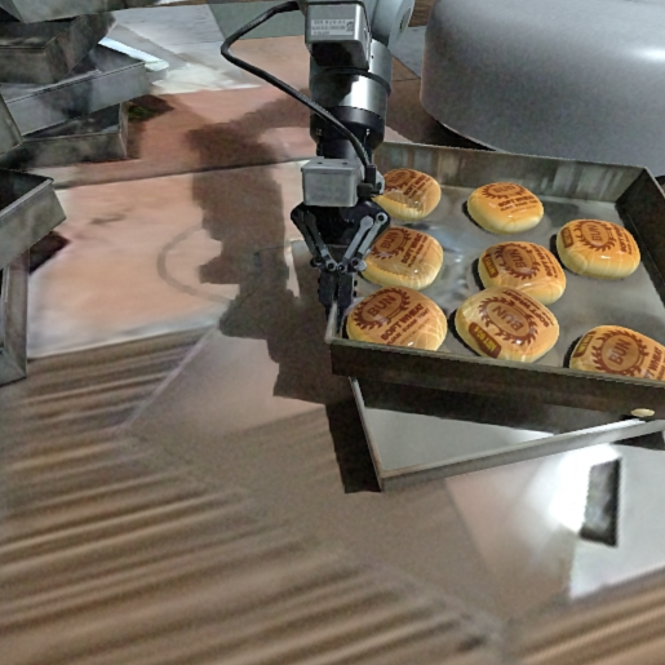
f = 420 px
What distance is there between point 571,403 and the bagged bun at pixel 510,318? around 0.098 m
I'm trying to figure out if the bagged bun at pixel 510,318 or point 31,226 is closer to the camera. Which? the bagged bun at pixel 510,318
Point 369,335 — depth? around 0.416 m
At what distance from the camera does point 593,266 appear? around 0.498 m
Find the depth of point 447,453. around 0.429 m
Point 85,31 nearer to the lens than point 456,367? Reply YES or NO. NO
Point 571,403 — depth? around 0.383 m
